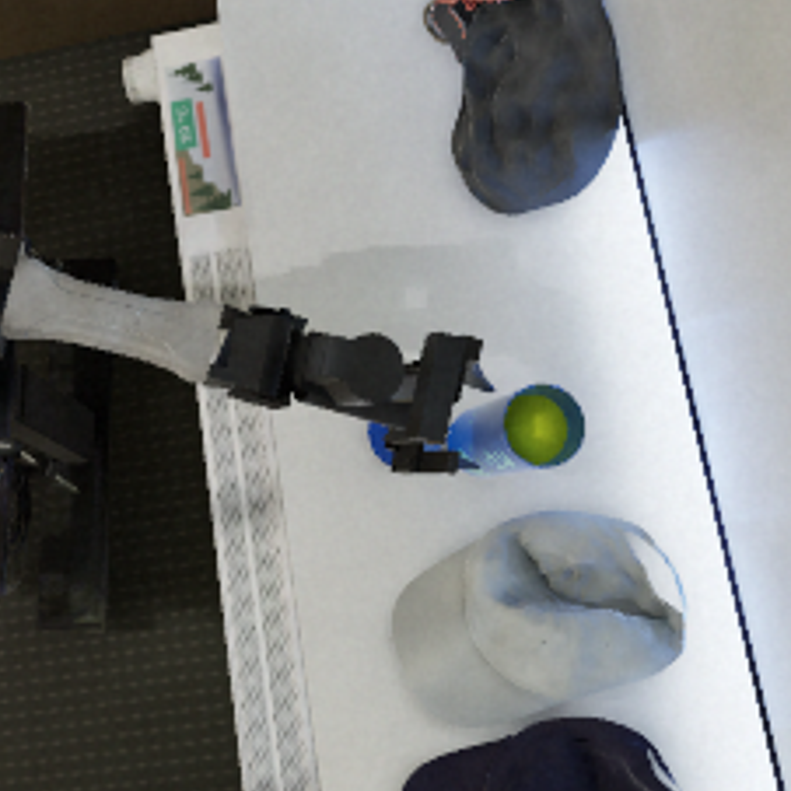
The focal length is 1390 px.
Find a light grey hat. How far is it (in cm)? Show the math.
Location: (491, 621)
Edges: (509, 518), (564, 699)
Apparent size = sqrt((564 - 509)**2 + (699 - 518)**2) = 189 px
Real size ~ 17.9 cm
Depth = focal length * real size / apparent size = 1390 * 17.9 / 189 = 131.6 cm
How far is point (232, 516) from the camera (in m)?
1.657
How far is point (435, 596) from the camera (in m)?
1.408
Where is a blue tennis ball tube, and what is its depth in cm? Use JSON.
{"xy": [474, 435], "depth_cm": 132.2}
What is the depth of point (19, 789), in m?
2.250
